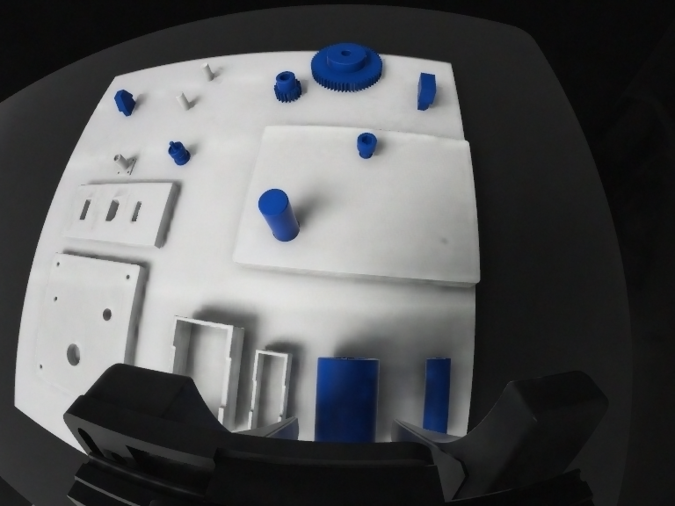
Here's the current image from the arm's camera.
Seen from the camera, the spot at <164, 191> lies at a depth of 21 centimetres.
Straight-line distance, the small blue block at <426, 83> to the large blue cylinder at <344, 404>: 22 centimetres.
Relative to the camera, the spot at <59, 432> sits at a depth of 16 centimetres.
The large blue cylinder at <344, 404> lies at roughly 14 centimetres from the camera.
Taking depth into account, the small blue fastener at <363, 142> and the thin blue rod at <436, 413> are 17 centimetres apart.
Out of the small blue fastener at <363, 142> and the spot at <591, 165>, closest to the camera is the small blue fastener at <363, 142>.
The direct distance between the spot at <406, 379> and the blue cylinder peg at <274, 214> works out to 12 centimetres.
